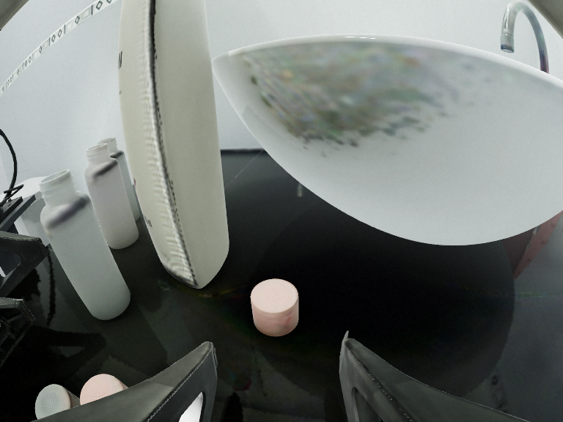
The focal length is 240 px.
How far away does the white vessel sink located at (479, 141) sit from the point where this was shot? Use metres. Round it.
Approx. 0.06 m
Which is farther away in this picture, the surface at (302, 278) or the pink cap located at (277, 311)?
The surface at (302, 278)
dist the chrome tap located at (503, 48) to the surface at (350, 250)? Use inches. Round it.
Approx. 12 in
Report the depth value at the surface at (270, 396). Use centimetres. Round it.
Approx. 8 cm
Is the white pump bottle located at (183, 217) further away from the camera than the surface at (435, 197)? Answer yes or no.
Yes
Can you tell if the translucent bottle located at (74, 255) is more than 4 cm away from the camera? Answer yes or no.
Yes
